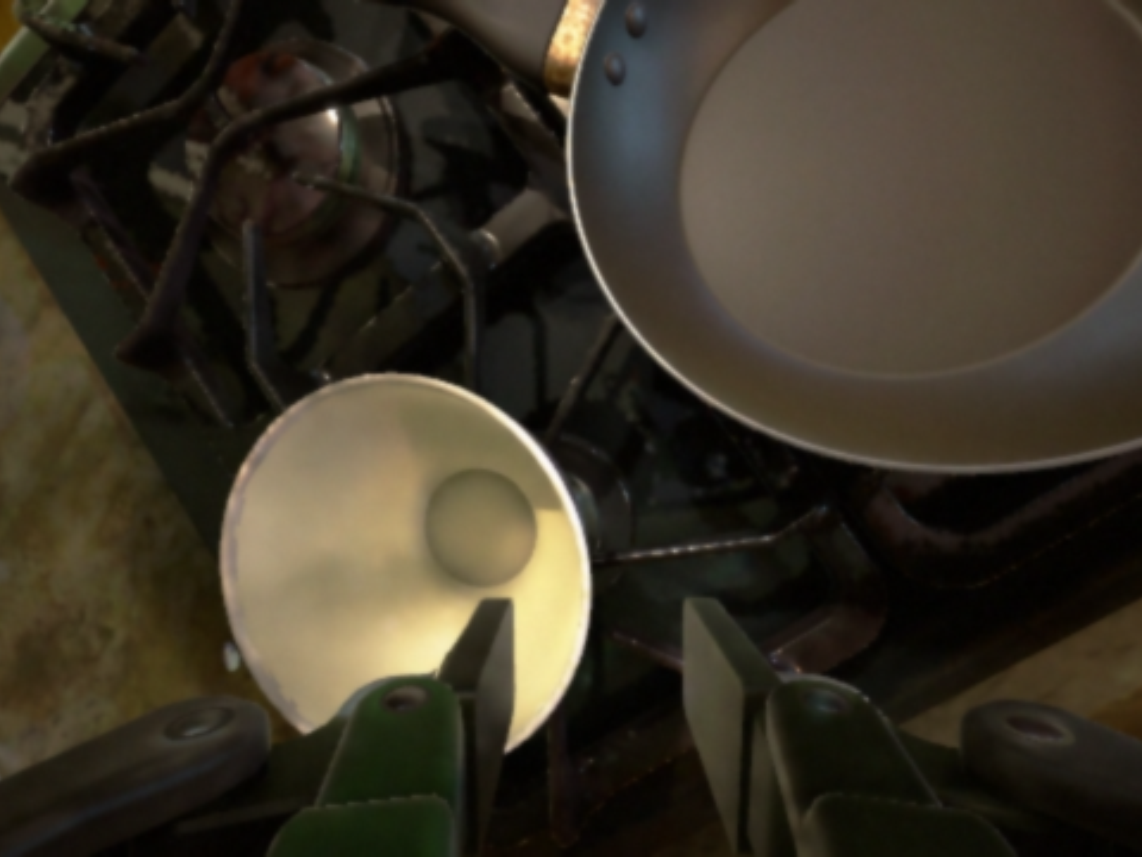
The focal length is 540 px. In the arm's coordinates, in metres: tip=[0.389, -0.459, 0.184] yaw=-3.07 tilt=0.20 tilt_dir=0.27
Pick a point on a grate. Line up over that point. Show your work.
Grate: at (55, 136)
Where the gripper would land: (652, 504)
Offset right in the image ≈ -0.317 m
Offset up in the image ≈ 0.191 m
Image right, in the arm's axes = (cos(yaw), sin(yaw)) = (cos(-3.07), sin(-3.07)) = (-0.997, -0.072)
Image up, in the arm's axes = (-sin(yaw), cos(yaw)) = (0.072, -0.997)
Move = offset right * image right + offset up * image up = -0.317 * (-0.997, -0.072) + 0.191 * (0.072, -0.997) = (0.330, -0.168) m
Target = tip + move = (0.389, -0.459) + (0.330, -0.168) = (0.719, -0.627) m
Length of the move = sqrt(0.330^2 + (-0.168)^2) = 0.370 m
Lined up before moving (within 0.02 m)? 0.370 >= 0.02, so no
